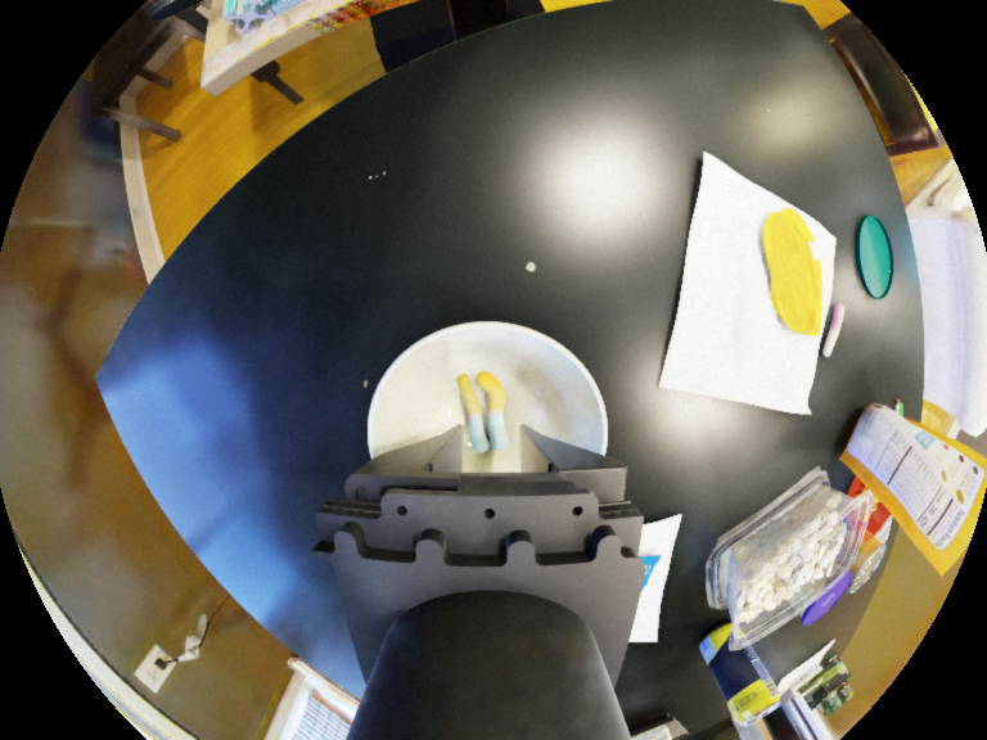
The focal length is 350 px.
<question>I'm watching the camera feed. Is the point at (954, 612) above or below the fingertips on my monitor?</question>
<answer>below</answer>
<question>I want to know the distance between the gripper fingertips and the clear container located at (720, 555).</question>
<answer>approx. 26.6 cm</answer>
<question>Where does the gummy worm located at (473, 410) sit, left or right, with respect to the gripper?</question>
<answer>left</answer>
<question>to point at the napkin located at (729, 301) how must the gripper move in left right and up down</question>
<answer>right 16.7 cm and up 8.1 cm</answer>
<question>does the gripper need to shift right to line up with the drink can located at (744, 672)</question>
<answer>yes</answer>
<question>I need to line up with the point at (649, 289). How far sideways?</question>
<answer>right 10.1 cm</answer>
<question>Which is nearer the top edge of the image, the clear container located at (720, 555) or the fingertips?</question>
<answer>the fingertips</answer>
